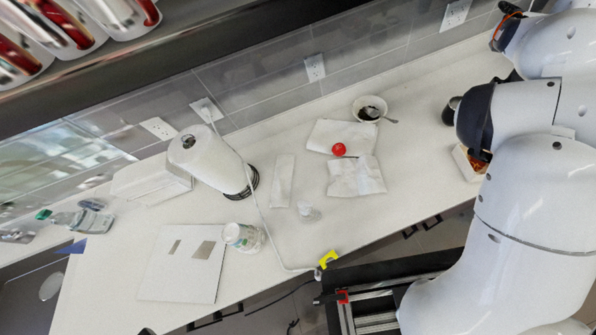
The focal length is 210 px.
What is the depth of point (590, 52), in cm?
25.9
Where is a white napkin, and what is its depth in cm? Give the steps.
Position in the image: (355, 136)
Edge pixels: (310, 134), (375, 141)
Span in pixels = √((375 − 310)² + (141 − 134)²) = 65 px
True span ≈ 28.5 cm
Distance = focal length × true span / span in pixels = 210 × 28.5 / 65 = 92.1 cm
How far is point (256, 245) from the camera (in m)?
0.72
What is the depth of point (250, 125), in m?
0.93
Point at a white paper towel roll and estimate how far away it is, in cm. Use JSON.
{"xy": [217, 159], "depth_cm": 67.0}
